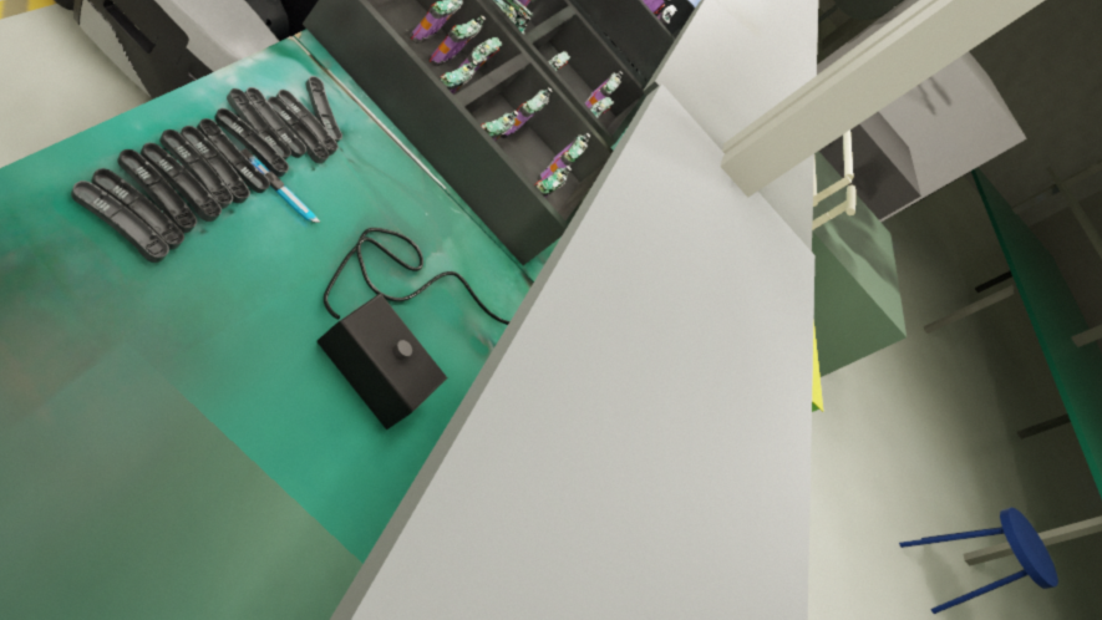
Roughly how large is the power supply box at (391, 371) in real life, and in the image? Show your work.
Actual size: about 13.9 cm
Endpoints: (347, 316), (418, 405)
Apparent size = sqrt((418 - 347)^2 + (405 - 316)^2) = 114 px
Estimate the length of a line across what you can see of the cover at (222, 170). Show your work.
Actual size: about 12.6 cm
Endpoints: (188, 125), (245, 200)
Apparent size = sqrt((245 - 188)^2 + (200 - 125)^2) = 94 px
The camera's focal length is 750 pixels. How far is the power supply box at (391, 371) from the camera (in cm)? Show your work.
Distance = focal length * actual size / apparent size = 750 * 13.9 / 114 = 91.4 cm
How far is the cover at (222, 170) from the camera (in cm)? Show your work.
Distance = focal length * actual size / apparent size = 750 * 12.6 / 94 = 100.5 cm
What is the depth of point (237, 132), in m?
1.03
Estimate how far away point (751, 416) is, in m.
0.73
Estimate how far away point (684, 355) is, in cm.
70.6
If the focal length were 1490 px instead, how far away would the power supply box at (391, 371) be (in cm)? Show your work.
Distance = focal length * actual size / apparent size = 1490 * 13.9 / 114 = 181.7 cm
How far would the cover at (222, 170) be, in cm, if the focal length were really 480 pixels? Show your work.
Distance = focal length * actual size / apparent size = 480 * 12.6 / 94 = 64.3 cm
